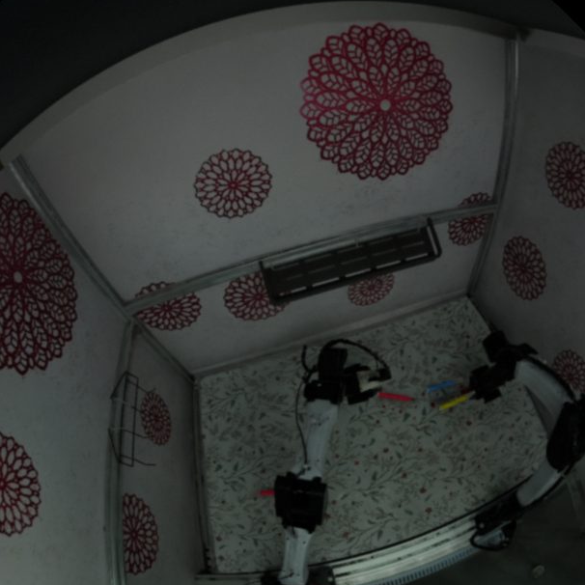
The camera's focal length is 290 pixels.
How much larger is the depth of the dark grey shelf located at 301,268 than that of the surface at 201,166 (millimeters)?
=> 205
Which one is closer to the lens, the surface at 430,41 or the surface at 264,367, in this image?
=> surface at 430,41
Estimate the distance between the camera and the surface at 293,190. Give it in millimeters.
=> 638
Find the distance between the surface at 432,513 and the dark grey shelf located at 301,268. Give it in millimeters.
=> 774
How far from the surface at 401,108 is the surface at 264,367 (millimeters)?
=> 898
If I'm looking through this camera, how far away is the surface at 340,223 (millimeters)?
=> 734
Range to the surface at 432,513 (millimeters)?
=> 558
